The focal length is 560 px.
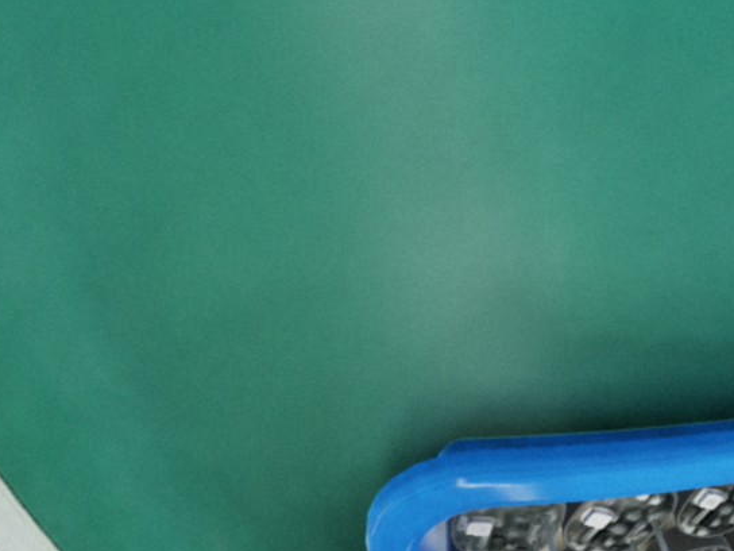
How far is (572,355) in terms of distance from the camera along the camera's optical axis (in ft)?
0.358

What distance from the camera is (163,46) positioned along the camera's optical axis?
9.2cm

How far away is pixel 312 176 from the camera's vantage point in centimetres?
9.9

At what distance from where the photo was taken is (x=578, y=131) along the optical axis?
9.0cm

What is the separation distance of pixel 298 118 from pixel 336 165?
0.011 meters

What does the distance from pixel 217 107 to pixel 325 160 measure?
0.072ft

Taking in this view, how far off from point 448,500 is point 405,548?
0.016 meters

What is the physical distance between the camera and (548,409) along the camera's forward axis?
11.5cm

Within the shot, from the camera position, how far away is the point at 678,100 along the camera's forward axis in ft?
0.280

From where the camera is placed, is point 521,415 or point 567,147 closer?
point 567,147

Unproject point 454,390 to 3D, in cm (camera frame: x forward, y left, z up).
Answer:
(11.5, -1.8, -2.4)

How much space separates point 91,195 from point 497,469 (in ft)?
0.305

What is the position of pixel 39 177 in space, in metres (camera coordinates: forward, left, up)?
(0.104, 0.069, 0.021)

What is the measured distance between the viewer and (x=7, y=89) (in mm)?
97

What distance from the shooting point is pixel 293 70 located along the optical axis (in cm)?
9.2

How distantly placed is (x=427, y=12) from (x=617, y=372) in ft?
0.265

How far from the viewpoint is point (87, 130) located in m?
0.099

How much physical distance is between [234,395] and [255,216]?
0.042m

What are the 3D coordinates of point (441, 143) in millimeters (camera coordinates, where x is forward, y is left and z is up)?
(94, -12, 23)

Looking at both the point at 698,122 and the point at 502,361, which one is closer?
the point at 698,122

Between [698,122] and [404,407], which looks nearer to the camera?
[698,122]
